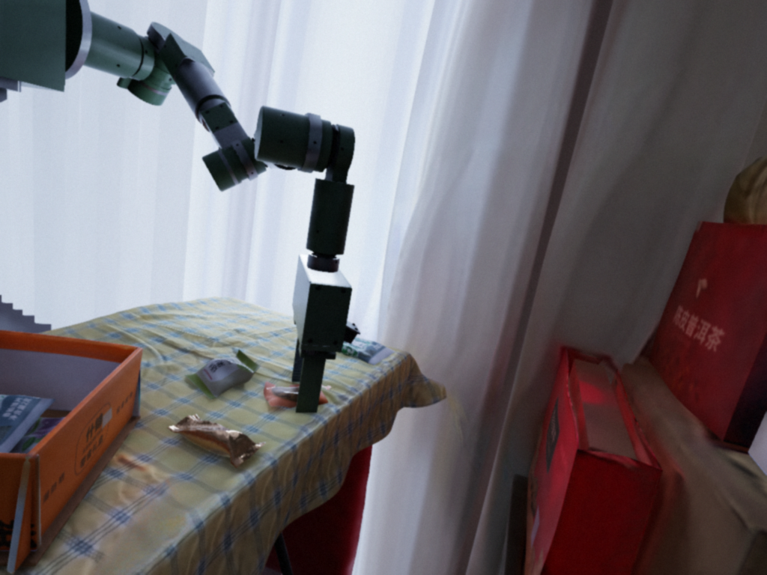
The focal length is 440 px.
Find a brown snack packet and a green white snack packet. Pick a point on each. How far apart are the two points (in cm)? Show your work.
Brown snack packet: at (239, 446), depth ~ 40.7 cm
Green white snack packet: at (240, 367), depth ~ 54.5 cm
Offset in the image plane ~ 6.4 cm
Depth offset = 54.5 - 40.7 = 13.8 cm
Total distance = sqrt(offset in the image plane**2 + depth offset**2) = sqrt(6.4**2 + 13.8**2) = 15.2 cm
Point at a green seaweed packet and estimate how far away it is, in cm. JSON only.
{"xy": [372, 353], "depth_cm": 70.1}
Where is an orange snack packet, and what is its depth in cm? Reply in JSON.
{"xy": [276, 396], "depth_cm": 51.6}
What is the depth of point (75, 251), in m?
1.78
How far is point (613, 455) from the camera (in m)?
0.41
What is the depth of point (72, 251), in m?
1.78
